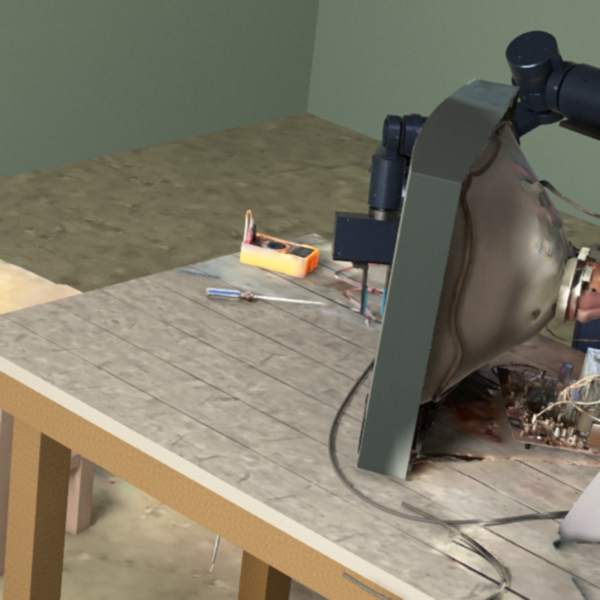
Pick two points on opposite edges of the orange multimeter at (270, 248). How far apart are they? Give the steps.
Actual size ≈ 14.0 cm
Edge pixels: (242, 241), (317, 260)
Apparent size = √((317 - 242)² + (260 - 241)²) = 77 px
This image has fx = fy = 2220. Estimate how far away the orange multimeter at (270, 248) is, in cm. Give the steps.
Distance = focal length · actual size / apparent size = 2220 · 14.0 / 77 = 403.6 cm
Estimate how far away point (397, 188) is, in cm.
373.6
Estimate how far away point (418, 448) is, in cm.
337.1
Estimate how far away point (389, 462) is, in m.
3.27
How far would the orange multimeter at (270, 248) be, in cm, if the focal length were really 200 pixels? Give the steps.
Distance = focal length · actual size / apparent size = 200 · 14.0 / 77 = 36.4 cm
